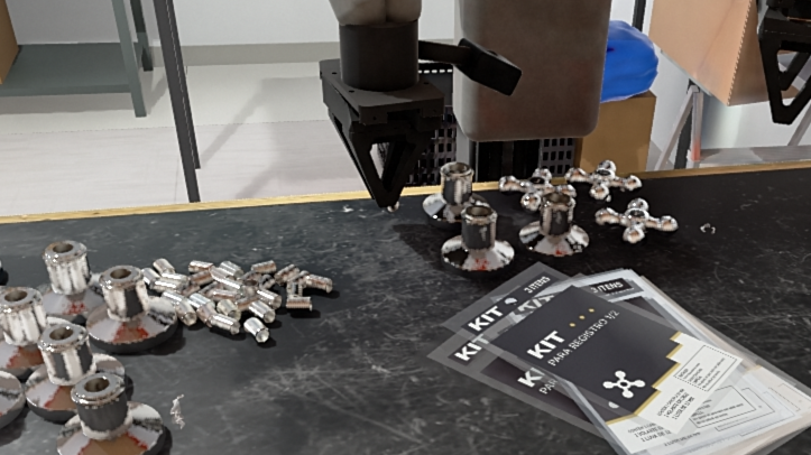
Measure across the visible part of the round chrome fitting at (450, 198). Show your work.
True span ≈ 5.1 cm
Edge pixels: (426, 220), (472, 180)
Span in the image = √((472 - 426)² + (220 - 180)²) = 61 px
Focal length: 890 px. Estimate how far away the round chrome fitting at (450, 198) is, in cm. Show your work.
Distance from the camera = focal length × true span / span in the image = 890 × 5.1 / 61 = 74.4 cm
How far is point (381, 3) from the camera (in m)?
0.617
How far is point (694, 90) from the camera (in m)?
2.073
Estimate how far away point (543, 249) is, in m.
0.701
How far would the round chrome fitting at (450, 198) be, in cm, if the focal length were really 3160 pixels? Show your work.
Distance from the camera = focal length × true span / span in the image = 3160 × 5.1 / 61 = 264.2 cm
